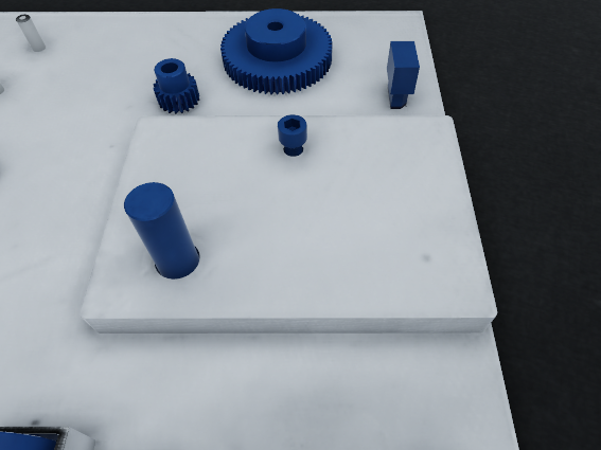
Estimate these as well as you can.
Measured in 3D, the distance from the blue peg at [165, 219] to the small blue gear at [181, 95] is 11.4 cm.
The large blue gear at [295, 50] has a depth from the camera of 25.6 cm.
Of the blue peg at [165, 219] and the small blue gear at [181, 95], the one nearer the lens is the blue peg.
